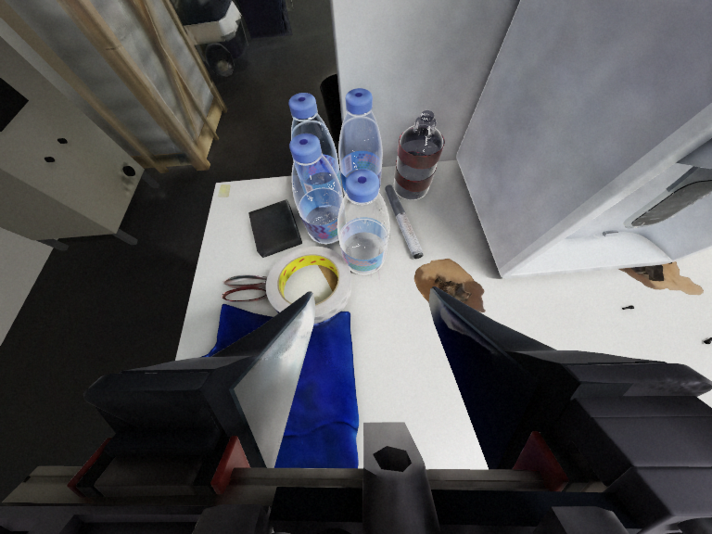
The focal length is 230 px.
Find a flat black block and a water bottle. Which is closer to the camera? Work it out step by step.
Flat black block: at (268, 227), depth ≈ 36.6 cm
Water bottle: at (308, 178), depth ≈ 25.6 cm
Compare the depths: 25.6 < 36.6
Closer: water bottle
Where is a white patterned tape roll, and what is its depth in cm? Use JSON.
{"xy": [274, 286], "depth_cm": 30.6}
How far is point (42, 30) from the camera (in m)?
0.920
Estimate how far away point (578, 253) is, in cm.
32.5
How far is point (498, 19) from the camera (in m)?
0.263
